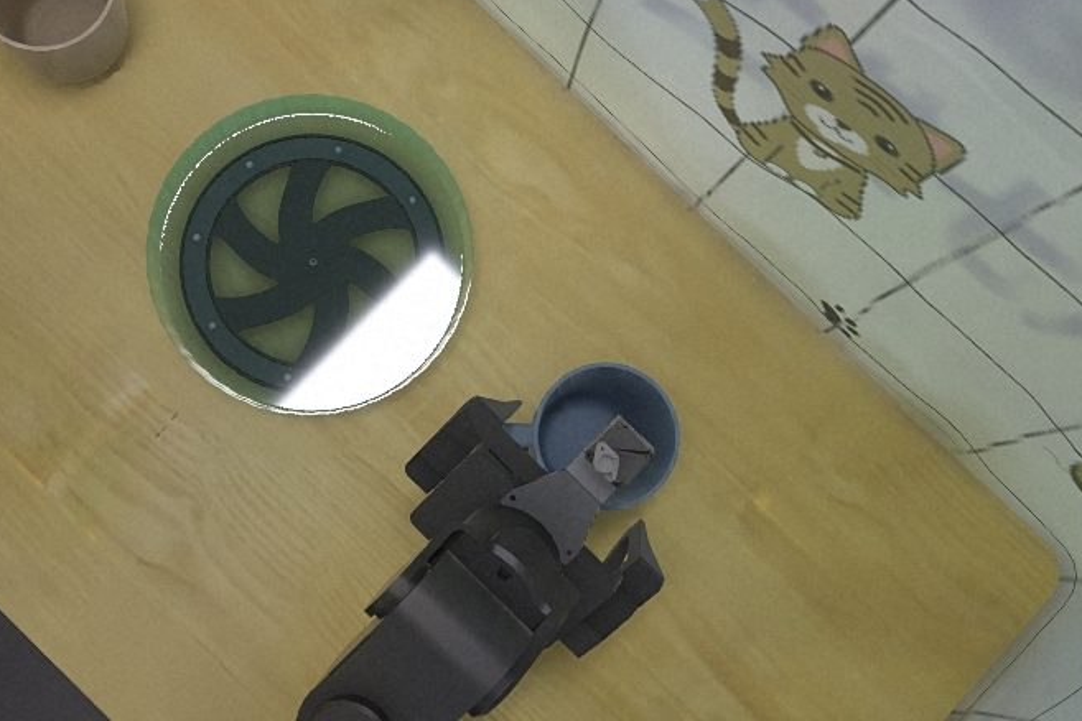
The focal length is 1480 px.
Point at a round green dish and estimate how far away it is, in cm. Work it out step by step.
Pixel: (280, 262)
Edges: (146, 254), (474, 254)
Apparent size = 474 - 146 = 328 px
Physical size ~ 21.1 cm
Depth = focal length * physical size / apparent size = 1480 * 21.1 / 328 = 95.2 cm
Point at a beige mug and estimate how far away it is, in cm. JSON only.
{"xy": [66, 13], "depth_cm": 98.8}
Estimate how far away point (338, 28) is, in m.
1.006
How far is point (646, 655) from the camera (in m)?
0.969
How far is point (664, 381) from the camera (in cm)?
99.4
